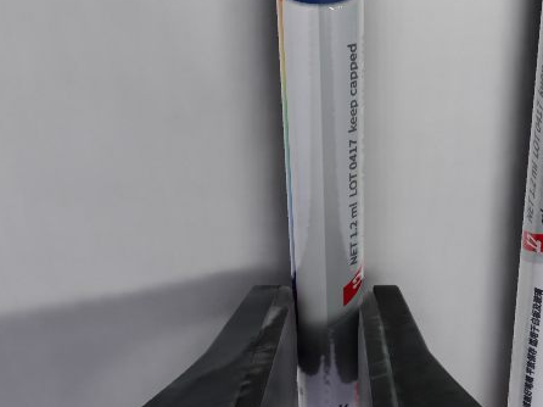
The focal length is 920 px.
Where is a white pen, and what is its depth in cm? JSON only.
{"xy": [329, 314], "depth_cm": 13.2}
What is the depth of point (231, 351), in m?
0.12
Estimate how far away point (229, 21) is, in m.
0.13
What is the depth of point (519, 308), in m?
0.15
